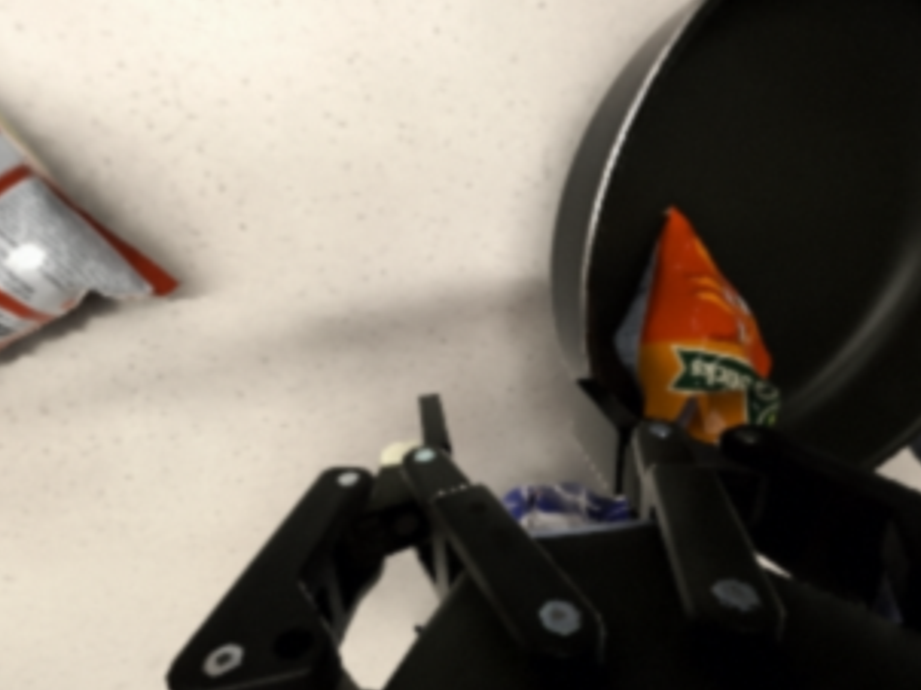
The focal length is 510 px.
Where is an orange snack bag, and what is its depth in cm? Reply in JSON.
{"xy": [693, 358], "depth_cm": 22.7}
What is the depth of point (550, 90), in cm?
23.3
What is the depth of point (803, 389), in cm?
33.7
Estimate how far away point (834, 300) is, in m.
0.321
